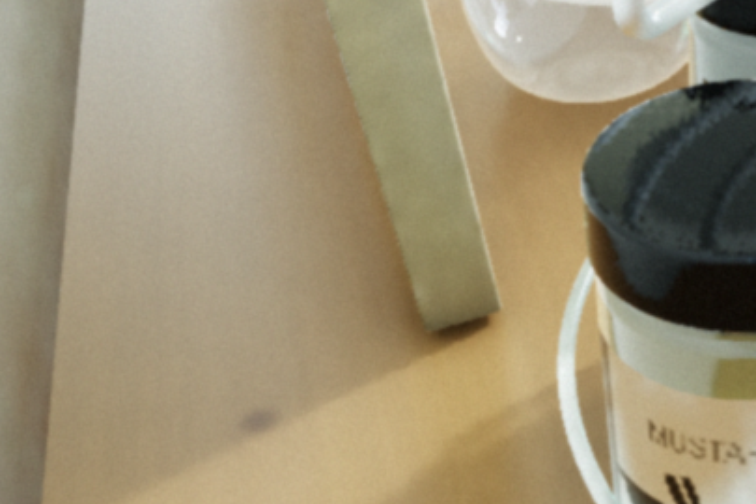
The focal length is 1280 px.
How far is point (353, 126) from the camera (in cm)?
40.3
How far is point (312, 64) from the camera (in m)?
0.439
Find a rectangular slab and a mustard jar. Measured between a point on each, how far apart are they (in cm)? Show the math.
Rectangular slab: at (413, 84), depth ≈ 27.5 cm
Mustard jar: at (682, 226), depth ≈ 16.4 cm
Offset across the image ≈ 5.7 cm
Depth offset = 27.5 − 16.4 = 11.1 cm
Distance = √(offset across the image² + depth offset²) = √(5.7² + 11.1²) = 12.5 cm
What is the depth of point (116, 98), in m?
0.441
